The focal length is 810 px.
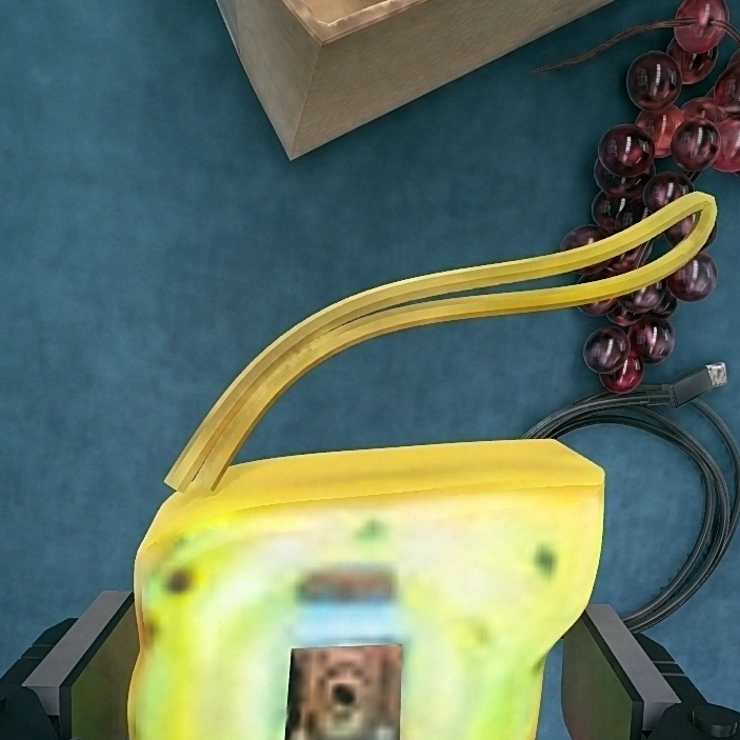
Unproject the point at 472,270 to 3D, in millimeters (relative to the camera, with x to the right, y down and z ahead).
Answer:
(18, -17, 142)

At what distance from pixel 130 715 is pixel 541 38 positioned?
30.5cm

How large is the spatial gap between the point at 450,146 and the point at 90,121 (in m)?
0.143

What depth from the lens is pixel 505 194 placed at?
0.342 metres

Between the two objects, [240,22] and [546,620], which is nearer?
[546,620]

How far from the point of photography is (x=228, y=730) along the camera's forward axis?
12.5 centimetres

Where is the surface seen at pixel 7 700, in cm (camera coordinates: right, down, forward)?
(-4.5, 4.1, 10.1)

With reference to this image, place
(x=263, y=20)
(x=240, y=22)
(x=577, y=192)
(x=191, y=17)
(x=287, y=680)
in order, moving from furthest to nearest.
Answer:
(x=577, y=192), (x=191, y=17), (x=240, y=22), (x=263, y=20), (x=287, y=680)

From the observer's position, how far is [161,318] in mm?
328

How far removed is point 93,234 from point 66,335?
1.63 inches

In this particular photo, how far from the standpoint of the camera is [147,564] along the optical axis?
0.400ft

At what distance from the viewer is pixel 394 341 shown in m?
0.341

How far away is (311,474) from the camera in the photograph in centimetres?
13.6

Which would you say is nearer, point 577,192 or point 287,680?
point 287,680

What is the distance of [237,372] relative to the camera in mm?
334

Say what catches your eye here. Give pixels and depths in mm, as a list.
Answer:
- yellow tape measure [358,674]: 126 mm
- cable [693,381]: 346 mm
- grapes [731,142]: 299 mm

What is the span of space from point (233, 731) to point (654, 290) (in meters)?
0.247

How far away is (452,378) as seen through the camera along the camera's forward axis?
0.346m
